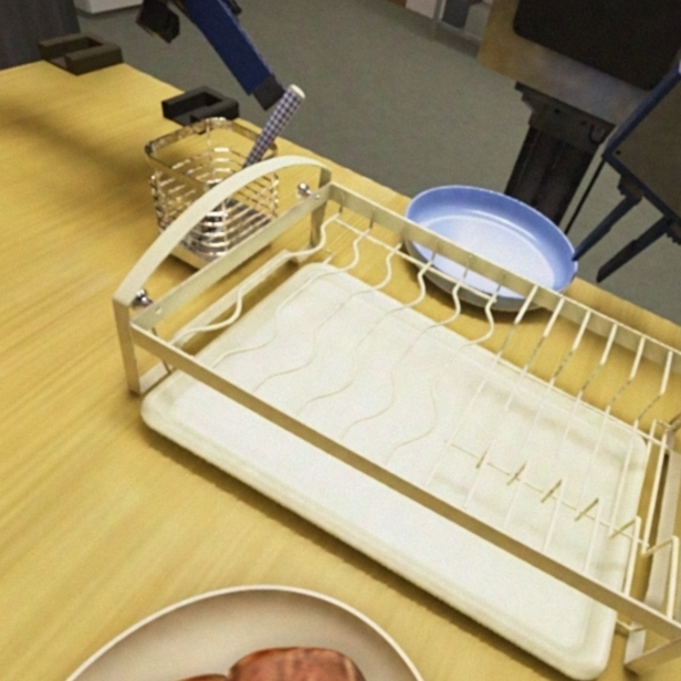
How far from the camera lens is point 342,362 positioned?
454 millimetres

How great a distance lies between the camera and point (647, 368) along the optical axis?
509 millimetres

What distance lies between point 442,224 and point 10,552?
1.739 feet

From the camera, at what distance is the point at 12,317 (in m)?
0.462

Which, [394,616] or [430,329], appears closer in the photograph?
[394,616]

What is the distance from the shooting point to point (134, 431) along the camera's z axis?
396 mm

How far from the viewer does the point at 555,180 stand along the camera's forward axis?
104.6 cm

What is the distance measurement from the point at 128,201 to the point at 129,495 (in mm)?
345

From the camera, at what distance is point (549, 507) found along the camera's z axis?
0.372 m

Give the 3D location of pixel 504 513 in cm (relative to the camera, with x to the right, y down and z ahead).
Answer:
(13.0, 13.7, 36.5)

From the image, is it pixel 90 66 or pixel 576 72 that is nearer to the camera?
pixel 576 72

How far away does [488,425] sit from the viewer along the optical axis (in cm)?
42.4

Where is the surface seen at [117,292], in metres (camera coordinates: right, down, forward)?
(-0.135, -0.026, 0.355)

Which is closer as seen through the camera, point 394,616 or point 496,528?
point 496,528

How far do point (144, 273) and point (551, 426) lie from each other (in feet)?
1.132

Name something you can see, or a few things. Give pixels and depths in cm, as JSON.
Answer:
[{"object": "checkered handle spoon", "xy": [287, 100], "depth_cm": 48.6}, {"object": "white dish rack", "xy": [647, 611], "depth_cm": 24.6}, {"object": "metal utensil basket", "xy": [173, 173], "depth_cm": 45.9}]

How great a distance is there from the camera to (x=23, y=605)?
1.013 ft

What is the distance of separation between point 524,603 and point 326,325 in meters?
0.290
